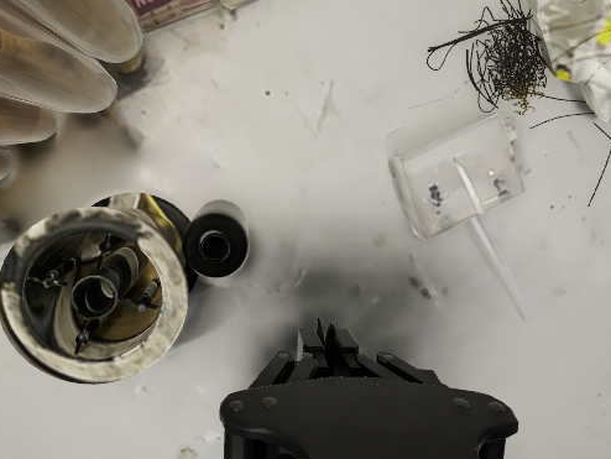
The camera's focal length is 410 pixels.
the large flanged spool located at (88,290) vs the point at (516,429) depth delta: 4.3 cm
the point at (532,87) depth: 24.0 cm
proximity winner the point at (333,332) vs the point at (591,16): the point at (333,332)
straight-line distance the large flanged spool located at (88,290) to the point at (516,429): 16.5 cm
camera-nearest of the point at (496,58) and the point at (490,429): the point at (490,429)
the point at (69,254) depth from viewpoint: 19.4 cm
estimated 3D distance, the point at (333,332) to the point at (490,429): 7.5 cm
